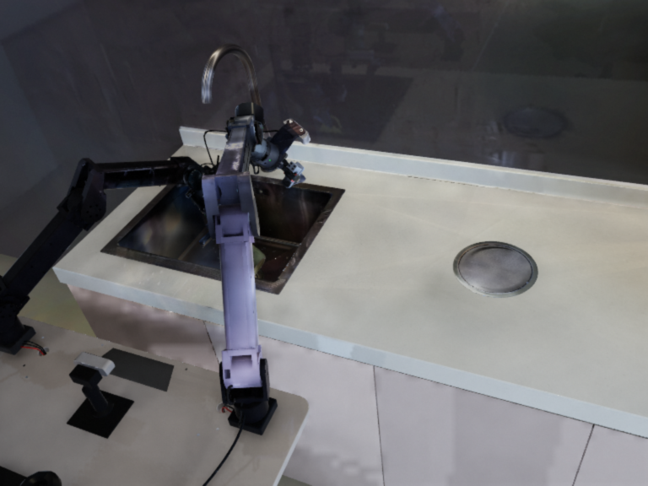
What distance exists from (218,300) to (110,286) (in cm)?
28.6

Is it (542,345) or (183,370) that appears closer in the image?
(542,345)

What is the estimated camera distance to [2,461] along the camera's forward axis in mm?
1070

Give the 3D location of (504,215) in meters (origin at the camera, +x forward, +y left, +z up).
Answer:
(1.358, -0.426, 0.065)

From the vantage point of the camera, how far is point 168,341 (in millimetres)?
1427

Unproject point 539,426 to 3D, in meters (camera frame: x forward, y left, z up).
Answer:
(1.066, -0.398, -0.339)

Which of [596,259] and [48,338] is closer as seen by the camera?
[596,259]

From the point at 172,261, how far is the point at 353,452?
2.099 ft

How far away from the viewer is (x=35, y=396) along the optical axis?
46.35 inches

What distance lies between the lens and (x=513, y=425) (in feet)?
3.594

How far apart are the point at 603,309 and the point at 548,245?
0.662 ft

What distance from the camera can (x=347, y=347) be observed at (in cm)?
113.2

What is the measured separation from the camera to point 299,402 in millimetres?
1095

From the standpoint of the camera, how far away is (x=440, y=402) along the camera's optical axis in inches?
44.96

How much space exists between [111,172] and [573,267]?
39.29 inches

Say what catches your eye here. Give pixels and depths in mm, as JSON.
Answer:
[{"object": "faucet", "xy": [221, 49], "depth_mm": 1315}]

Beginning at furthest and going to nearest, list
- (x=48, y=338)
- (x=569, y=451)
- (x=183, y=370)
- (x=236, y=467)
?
(x=48, y=338)
(x=183, y=370)
(x=569, y=451)
(x=236, y=467)

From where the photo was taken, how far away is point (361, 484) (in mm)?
1516
